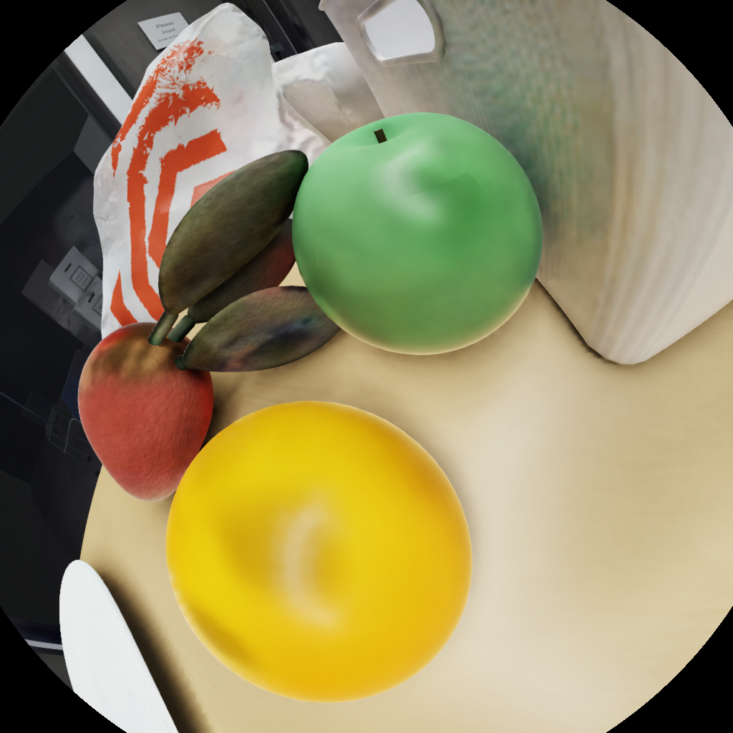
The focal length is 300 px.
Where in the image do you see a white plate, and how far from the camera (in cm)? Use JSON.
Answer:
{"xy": [99, 580], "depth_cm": 9.8}

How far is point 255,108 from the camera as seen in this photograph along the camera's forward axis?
17.9 centimetres

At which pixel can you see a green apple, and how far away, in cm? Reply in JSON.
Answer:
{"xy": [439, 192], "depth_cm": 5.5}

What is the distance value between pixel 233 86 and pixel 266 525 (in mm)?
290

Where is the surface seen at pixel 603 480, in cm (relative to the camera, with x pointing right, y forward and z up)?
(7.5, 7.0, -3.6)

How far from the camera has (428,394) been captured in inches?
4.35

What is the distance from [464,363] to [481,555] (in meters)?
0.07

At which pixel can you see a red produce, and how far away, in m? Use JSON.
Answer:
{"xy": [135, 384], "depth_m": 0.095}

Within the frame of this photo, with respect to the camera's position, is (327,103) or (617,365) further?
(327,103)

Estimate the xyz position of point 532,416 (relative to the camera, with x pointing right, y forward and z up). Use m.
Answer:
(0.056, 0.091, -0.017)

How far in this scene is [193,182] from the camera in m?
0.20

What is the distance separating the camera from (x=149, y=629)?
94 millimetres

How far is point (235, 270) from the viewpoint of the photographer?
4.29 inches

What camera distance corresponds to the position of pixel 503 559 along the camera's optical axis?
0.07 metres

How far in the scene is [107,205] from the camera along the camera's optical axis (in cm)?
18.5

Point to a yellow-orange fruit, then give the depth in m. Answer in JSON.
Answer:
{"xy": [288, 557], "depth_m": 0.039}

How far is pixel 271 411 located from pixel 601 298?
97 mm

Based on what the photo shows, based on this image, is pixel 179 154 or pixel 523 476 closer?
pixel 523 476

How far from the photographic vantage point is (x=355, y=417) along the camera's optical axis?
0.209 feet

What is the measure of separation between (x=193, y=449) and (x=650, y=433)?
0.612 feet

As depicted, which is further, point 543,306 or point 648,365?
point 543,306
